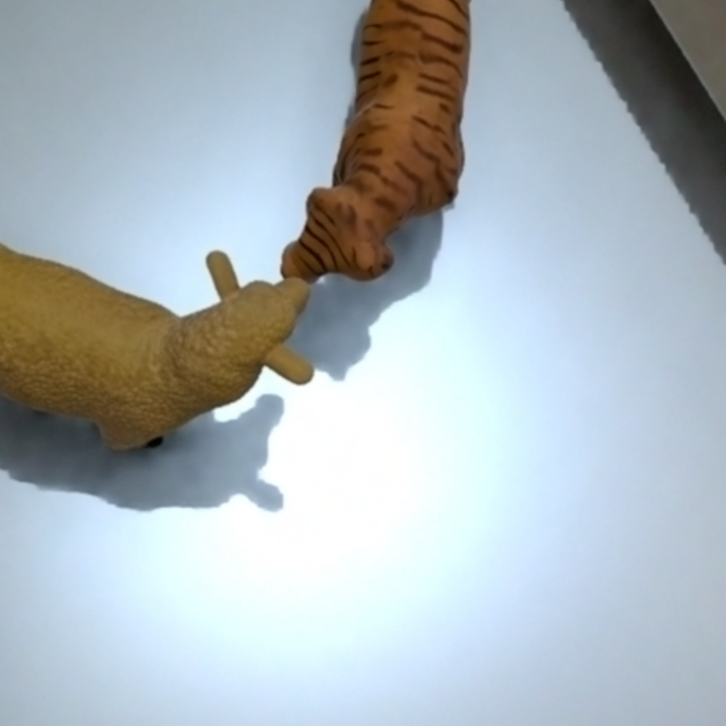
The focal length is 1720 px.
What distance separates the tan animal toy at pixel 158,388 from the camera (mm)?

It's about 327 mm away.

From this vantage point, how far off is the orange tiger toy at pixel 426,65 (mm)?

350 mm, roughly.

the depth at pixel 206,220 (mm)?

Depth: 391 mm.

